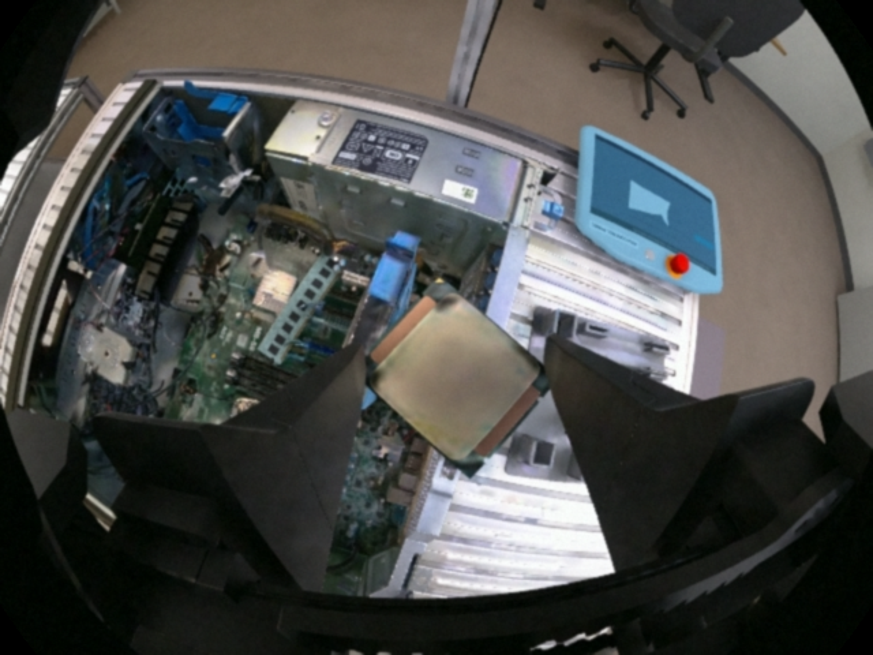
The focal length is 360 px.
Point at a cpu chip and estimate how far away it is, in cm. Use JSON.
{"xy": [474, 369], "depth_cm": 11.3}
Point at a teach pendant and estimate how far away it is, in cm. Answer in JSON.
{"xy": [640, 217], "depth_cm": 44.4}
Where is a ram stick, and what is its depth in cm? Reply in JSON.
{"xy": [287, 333], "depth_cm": 36.1}
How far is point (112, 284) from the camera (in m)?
0.266
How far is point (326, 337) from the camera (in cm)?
37.1
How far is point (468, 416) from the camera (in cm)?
11.0
